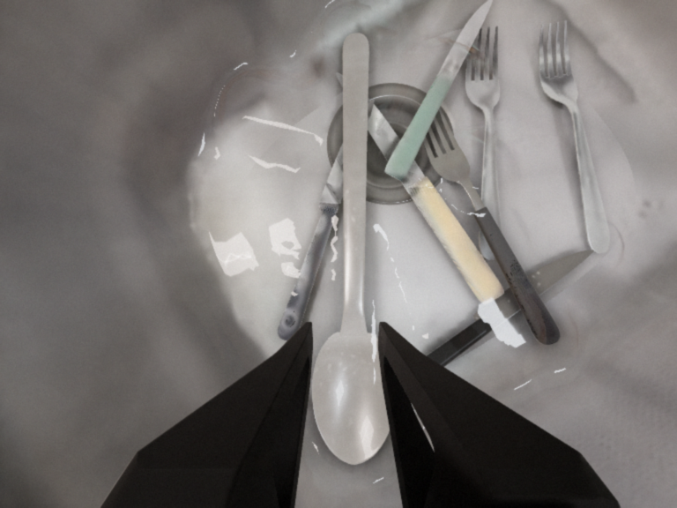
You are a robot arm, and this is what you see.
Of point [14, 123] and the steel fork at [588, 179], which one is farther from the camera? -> the steel fork at [588, 179]
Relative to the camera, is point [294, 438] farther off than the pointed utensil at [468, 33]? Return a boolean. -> false
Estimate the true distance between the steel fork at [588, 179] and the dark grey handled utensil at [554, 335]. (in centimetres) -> about 11.2 cm
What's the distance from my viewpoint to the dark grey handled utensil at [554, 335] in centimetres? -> about 15.8 cm
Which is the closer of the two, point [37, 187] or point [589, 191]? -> point [37, 187]
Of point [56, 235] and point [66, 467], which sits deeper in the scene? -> point [56, 235]
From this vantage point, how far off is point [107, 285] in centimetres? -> about 12.8 cm
